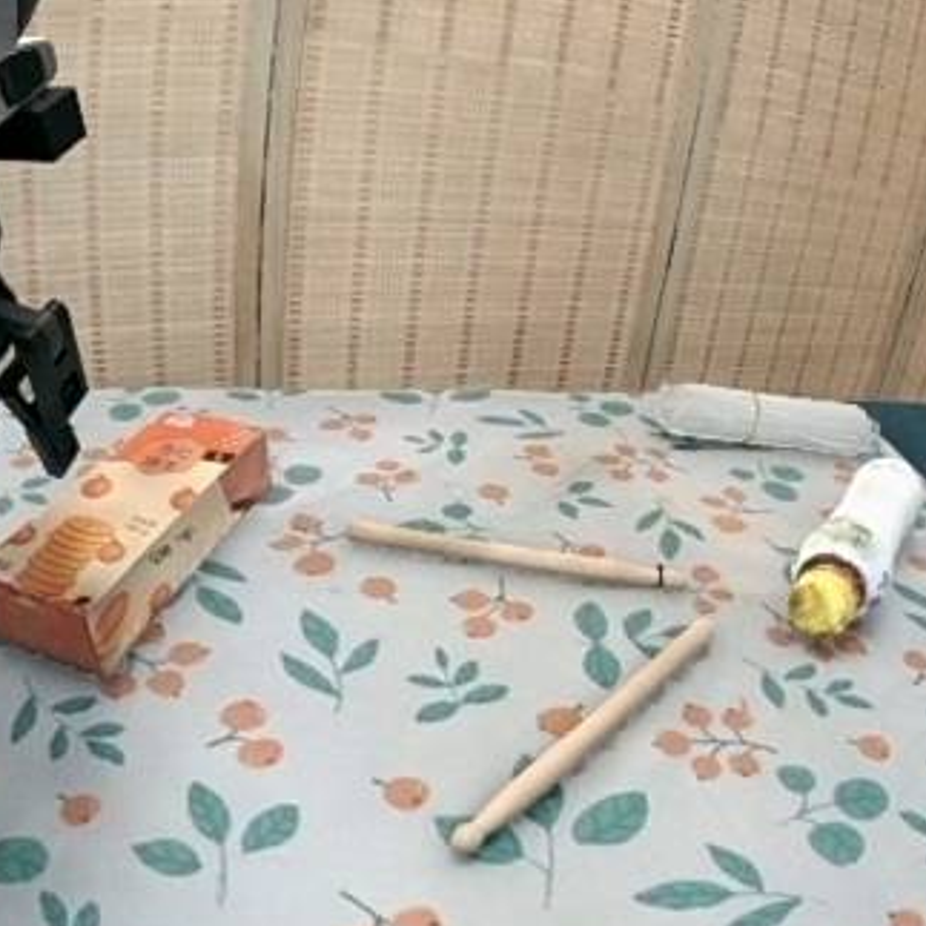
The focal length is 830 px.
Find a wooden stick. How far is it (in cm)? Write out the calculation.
Pixel: (457, 546)
Edges: (347, 530), (688, 582)
Span in the image = √((688 − 347)² + (582 − 530)²) = 345 px
Actual span ≈ 23.9 cm
Depth = focal length × actual span / span in the image = 830 × 23.9 / 345 = 57.5 cm
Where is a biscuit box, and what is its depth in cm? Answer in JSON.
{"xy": [139, 549], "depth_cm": 43.6}
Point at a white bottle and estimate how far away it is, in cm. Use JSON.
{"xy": [870, 557], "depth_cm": 53.3}
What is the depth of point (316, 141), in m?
0.774
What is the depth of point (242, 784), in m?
0.369
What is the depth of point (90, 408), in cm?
67.0
